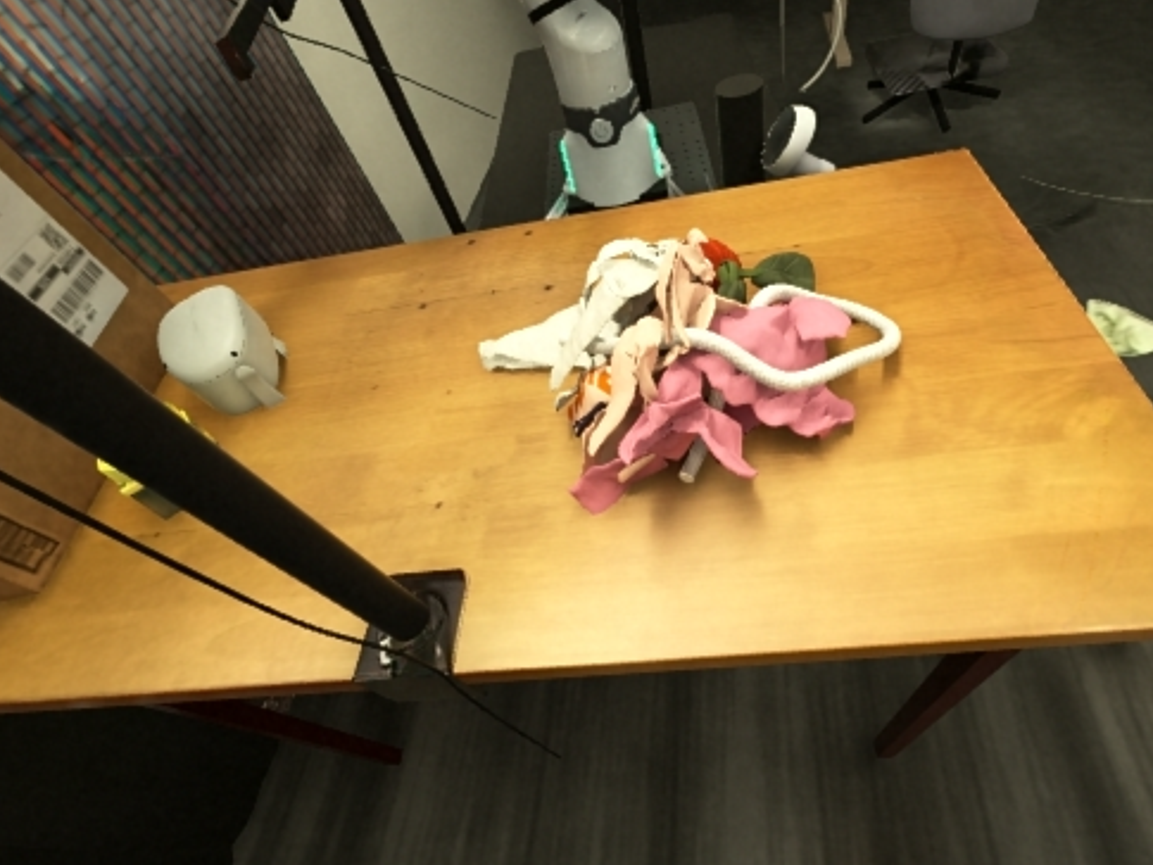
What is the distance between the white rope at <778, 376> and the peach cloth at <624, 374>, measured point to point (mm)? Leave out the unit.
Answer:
116
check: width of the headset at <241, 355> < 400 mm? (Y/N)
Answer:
Y
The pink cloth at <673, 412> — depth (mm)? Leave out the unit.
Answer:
387
